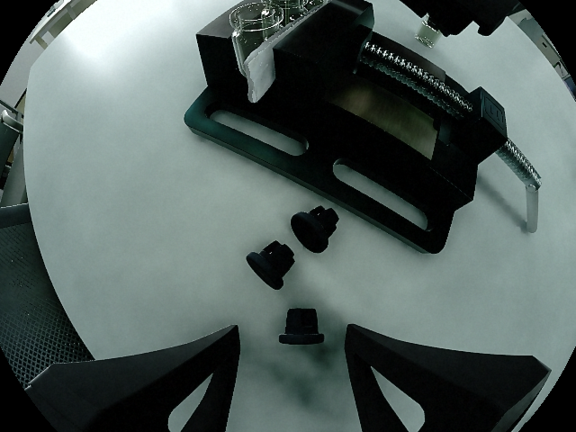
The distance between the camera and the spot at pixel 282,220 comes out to 0.098 metres.
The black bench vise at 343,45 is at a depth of 0.070 metres.
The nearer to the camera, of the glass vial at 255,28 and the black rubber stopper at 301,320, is the glass vial.
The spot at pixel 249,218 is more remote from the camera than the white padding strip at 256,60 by 0.038 metres.
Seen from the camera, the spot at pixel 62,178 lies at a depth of 0.103 metres.
